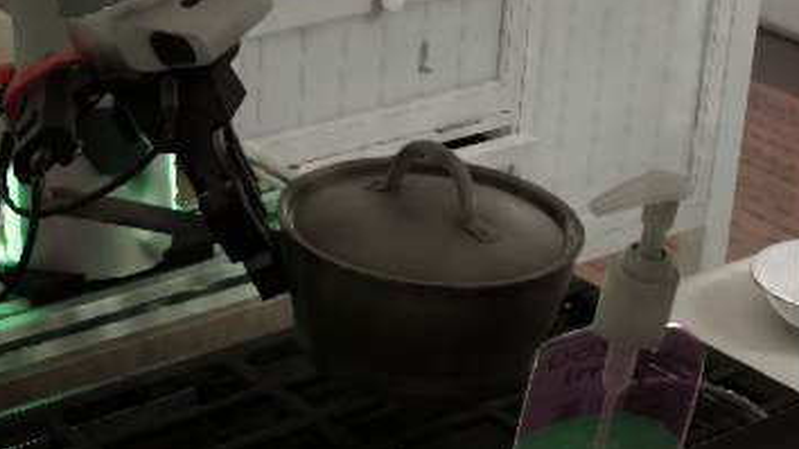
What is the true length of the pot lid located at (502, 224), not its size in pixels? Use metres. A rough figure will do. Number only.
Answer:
0.2
